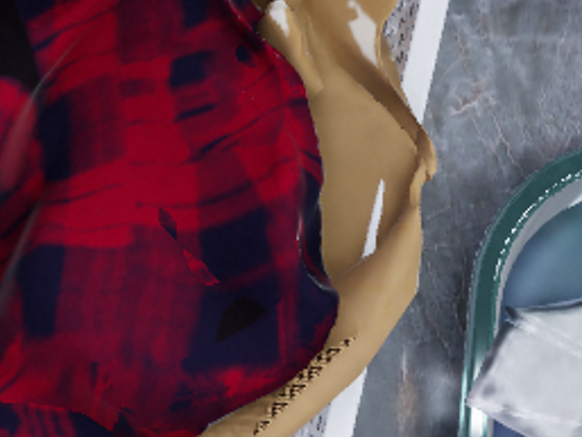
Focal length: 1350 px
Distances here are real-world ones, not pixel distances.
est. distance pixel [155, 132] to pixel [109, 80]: 31 millimeters.
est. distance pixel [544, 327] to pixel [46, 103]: 239 millimeters.
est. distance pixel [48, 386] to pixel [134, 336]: 54 millimeters.
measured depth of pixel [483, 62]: 701 millimeters.
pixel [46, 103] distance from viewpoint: 597 millimeters.
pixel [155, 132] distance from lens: 598 millimeters.
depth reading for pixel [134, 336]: 570 millimeters.
